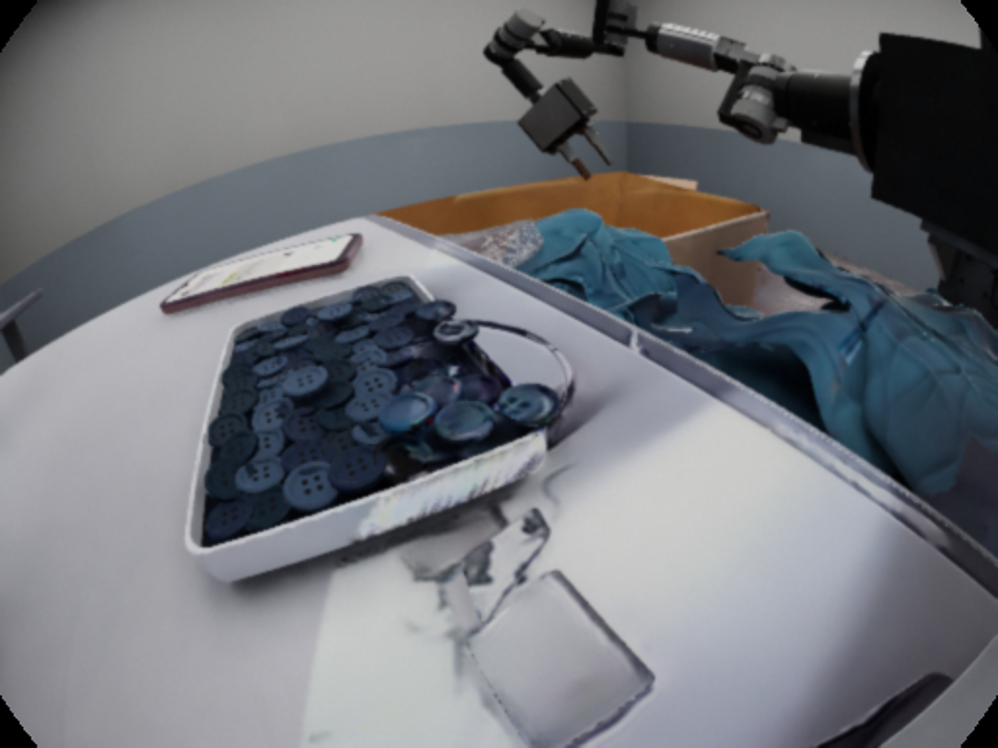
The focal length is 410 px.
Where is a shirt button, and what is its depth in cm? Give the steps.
Location: (396, 413)
Edge pixels: (382, 426), (434, 400)
Apparent span = sqrt((434 - 382)^2 + (426 - 400)^2) = 58 px
Real span ≈ 1.4 cm
Depth = focal length * real span / apparent span = 410 * 1.4 / 58 = 9.9 cm
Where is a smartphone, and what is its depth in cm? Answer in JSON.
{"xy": [277, 271], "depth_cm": 23.9}
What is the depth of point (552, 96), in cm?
59.6
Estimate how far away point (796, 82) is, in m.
0.418
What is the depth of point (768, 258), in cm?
25.3
